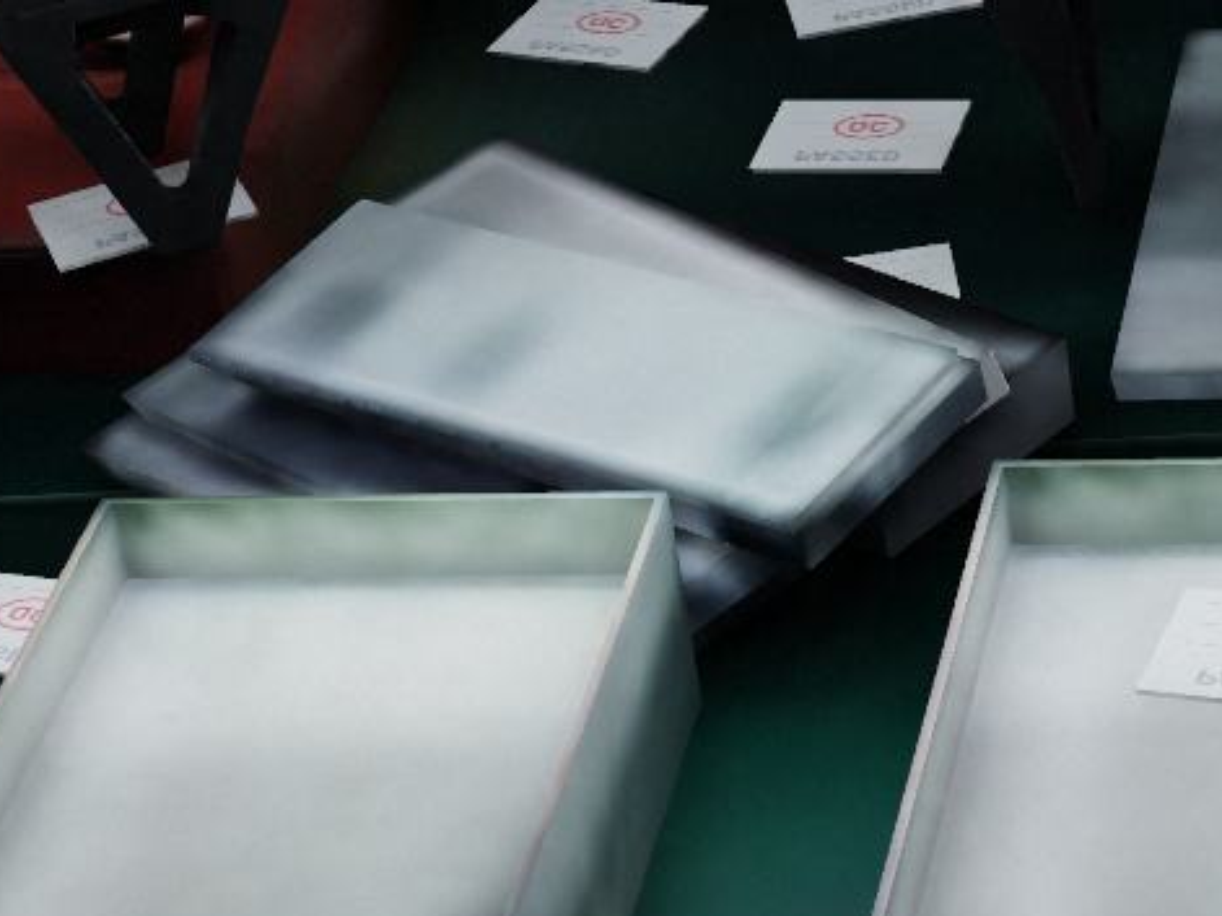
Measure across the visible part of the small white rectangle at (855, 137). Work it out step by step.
True size ≈ 4.6 cm
Endpoints: (765, 137), (956, 137)
Size in pixels = 956 − 765 = 191 px
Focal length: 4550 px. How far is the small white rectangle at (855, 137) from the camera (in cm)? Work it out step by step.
Distance from the camera = focal length × true size / size in pixels = 4550 × 4.6 / 191 = 109.6 cm
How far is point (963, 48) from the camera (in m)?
1.100
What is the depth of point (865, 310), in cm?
93.5
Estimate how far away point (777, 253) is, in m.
0.983
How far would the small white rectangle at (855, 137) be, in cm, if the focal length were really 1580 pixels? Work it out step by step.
Distance from the camera = focal length × true size / size in pixels = 1580 × 4.6 / 191 = 38.1 cm
